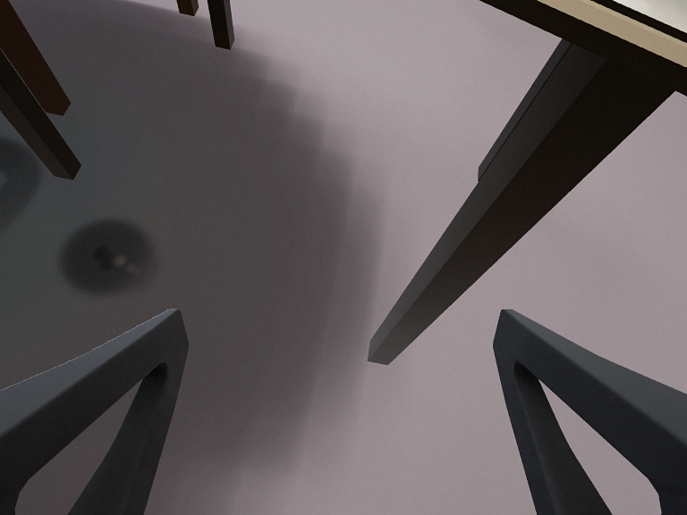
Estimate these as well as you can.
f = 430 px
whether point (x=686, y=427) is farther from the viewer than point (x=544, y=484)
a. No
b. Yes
a
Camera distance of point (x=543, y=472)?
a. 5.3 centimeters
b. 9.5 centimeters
b
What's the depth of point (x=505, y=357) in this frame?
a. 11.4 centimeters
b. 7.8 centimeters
a
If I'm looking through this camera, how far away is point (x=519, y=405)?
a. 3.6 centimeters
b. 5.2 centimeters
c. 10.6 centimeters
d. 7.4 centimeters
c
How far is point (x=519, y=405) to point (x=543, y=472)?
1.5 centimeters.
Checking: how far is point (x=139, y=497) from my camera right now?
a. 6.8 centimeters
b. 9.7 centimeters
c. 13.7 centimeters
b
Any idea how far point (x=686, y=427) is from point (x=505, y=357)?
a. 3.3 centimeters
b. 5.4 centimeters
b
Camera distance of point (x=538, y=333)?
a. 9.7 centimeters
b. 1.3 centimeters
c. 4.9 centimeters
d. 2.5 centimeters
a
